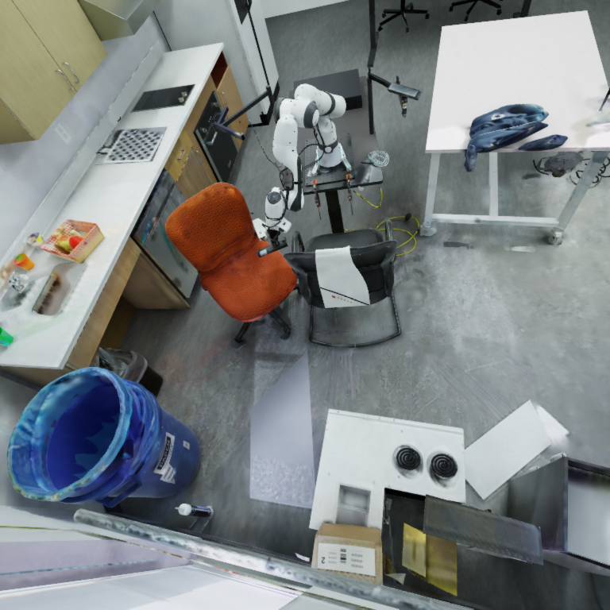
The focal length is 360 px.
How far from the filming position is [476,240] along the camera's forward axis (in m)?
2.67

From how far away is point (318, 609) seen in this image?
0.93 meters

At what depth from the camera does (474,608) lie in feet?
4.94

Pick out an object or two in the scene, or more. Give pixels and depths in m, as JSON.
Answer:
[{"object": "white towel", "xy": [346, 281], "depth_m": 1.778}, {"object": "black chair", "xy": [382, 258], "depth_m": 1.897}, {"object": "blue bin", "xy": [83, 448], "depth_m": 1.909}, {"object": "toy counter", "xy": [350, 446], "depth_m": 1.652}, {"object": "dark blue jacket", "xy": [492, 125], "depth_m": 2.032}]

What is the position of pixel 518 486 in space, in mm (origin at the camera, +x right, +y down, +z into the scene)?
(997, 848, 1692)

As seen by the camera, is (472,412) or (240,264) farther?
(240,264)

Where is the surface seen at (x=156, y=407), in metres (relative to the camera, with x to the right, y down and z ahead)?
(-0.742, 0.515, 1.814)

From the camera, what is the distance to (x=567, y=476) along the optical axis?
48.32 inches

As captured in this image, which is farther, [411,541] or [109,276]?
[109,276]

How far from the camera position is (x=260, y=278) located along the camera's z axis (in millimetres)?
2254

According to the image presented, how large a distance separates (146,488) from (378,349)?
1.52 m

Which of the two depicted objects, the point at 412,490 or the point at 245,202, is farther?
the point at 245,202

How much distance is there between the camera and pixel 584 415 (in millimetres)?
1935

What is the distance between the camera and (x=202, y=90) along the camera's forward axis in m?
2.98

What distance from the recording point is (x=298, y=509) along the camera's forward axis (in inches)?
77.47

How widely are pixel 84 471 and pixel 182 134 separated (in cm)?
228.2

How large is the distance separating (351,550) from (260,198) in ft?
9.39

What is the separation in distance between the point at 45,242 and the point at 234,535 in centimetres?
195.8
